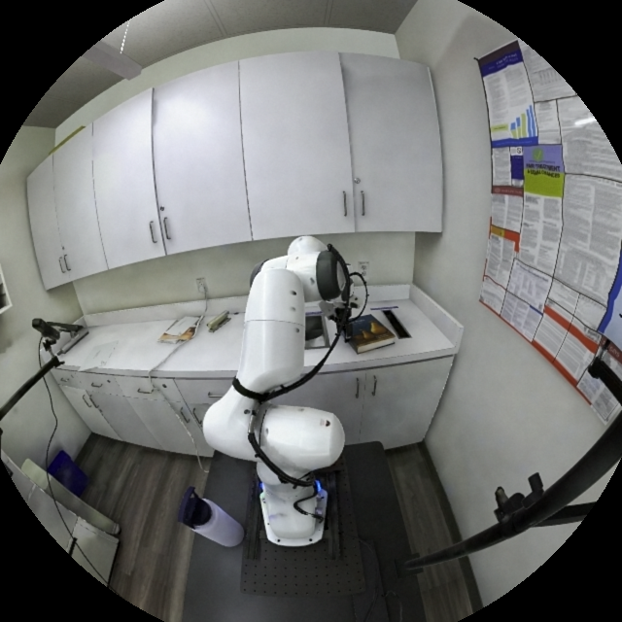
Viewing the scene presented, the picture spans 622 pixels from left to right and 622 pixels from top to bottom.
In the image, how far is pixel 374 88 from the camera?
0.688m

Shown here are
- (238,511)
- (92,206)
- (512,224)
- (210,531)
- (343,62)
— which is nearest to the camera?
(210,531)

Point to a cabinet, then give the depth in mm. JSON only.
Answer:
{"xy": [55, 271], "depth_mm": 936}

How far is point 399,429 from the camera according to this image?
1175 mm

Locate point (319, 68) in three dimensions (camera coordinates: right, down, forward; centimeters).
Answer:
(3.6, -104.5, 63.6)

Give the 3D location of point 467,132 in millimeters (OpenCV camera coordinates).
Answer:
(624, -709, 602)

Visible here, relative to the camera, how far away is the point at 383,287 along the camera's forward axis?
4.681ft

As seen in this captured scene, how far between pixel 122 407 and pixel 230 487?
1.066 metres

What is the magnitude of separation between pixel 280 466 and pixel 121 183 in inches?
52.85

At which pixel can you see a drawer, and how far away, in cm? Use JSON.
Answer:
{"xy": [128, 383], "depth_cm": 97.7}

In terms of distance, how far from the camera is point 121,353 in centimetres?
107.2

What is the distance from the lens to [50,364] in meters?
0.400

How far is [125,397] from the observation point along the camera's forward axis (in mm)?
1032

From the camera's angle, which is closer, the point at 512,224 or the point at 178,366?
the point at 512,224

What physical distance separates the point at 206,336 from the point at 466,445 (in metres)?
1.448

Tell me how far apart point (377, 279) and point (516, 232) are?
936 mm

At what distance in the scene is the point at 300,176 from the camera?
86.9 cm

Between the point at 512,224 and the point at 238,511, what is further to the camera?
the point at 512,224

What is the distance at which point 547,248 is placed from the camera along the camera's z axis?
408 millimetres
